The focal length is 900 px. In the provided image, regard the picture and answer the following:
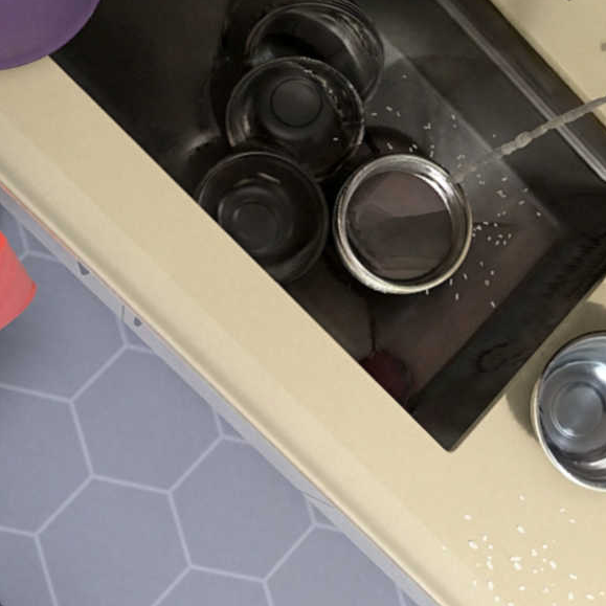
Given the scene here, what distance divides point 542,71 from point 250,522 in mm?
972

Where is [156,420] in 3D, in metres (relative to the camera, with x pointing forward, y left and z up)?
(1.577, 0.256, -0.205)

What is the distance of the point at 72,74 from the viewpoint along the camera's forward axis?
1026mm

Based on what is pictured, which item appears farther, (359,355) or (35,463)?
(35,463)

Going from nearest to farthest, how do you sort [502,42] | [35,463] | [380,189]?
[502,42]
[380,189]
[35,463]

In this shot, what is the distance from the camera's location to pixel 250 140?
104.3 cm

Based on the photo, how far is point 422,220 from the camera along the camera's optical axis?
40.37 inches

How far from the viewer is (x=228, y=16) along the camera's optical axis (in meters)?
1.069

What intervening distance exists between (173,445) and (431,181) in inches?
30.24

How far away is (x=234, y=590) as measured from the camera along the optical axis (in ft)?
5.160

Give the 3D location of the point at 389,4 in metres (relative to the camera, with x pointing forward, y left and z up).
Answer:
(1.032, -0.098, 0.336)

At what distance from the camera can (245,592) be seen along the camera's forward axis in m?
1.576

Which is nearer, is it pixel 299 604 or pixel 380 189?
pixel 380 189

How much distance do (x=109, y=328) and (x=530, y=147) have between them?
836mm

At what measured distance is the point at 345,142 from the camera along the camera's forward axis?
3.390ft

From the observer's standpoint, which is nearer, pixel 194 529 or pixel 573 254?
pixel 573 254

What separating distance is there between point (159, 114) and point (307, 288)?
26.0 cm

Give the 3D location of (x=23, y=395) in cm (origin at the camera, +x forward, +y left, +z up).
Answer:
(153.7, 47.5, -15.7)

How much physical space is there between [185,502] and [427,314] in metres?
0.693

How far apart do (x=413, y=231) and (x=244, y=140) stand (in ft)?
0.715

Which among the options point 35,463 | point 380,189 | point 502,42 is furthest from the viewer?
point 35,463

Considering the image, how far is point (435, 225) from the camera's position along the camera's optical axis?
102.8 cm

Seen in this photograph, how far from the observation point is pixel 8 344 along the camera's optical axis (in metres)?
1.541
